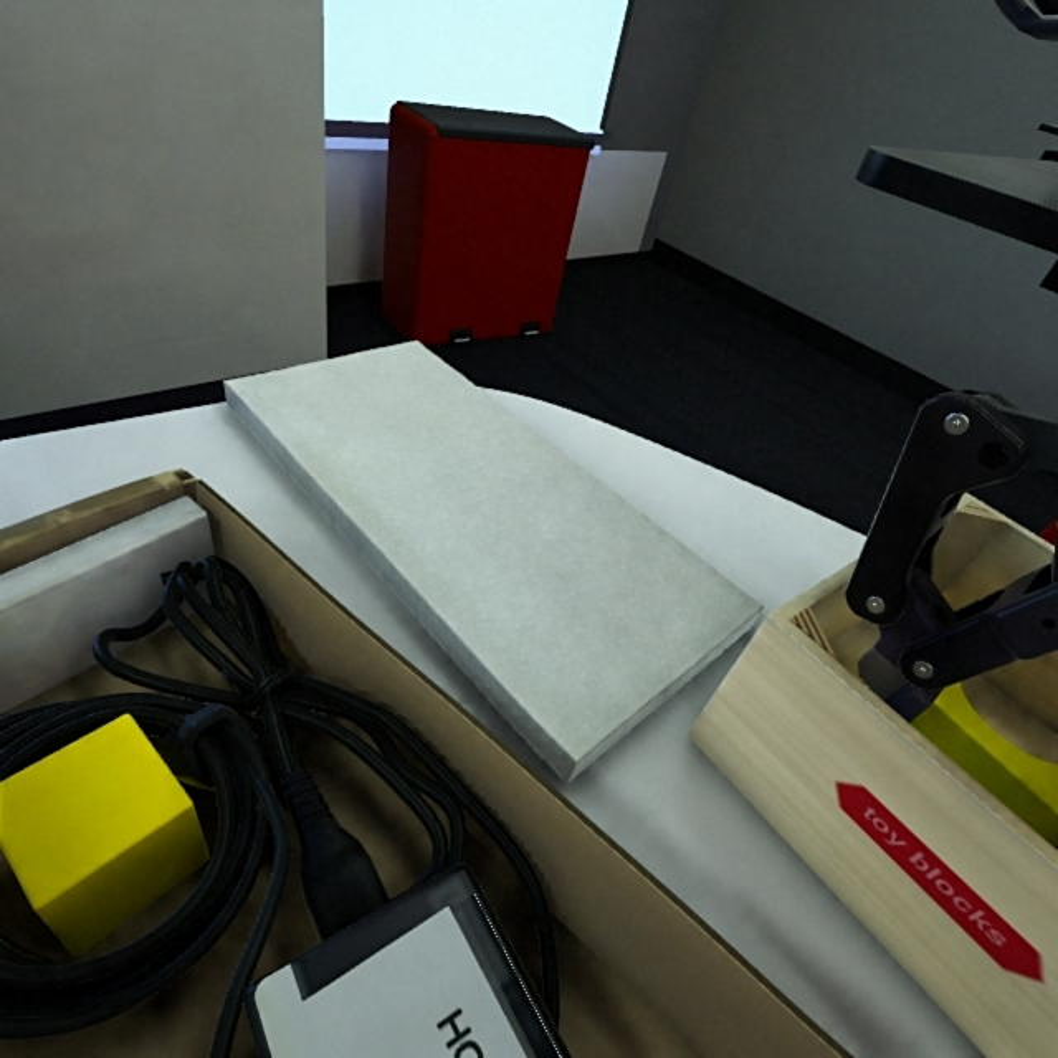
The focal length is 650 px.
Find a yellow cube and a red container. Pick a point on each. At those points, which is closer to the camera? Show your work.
Yellow cube: at (113, 857), depth ~ 13.0 cm
Red container: at (473, 235), depth ~ 180.0 cm
Comparison: 13.0 < 180.0
Closer to the camera: yellow cube
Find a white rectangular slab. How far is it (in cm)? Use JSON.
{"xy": [455, 534], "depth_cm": 24.6}
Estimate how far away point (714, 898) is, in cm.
17.8
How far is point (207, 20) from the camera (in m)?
1.192
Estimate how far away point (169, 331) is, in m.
1.481
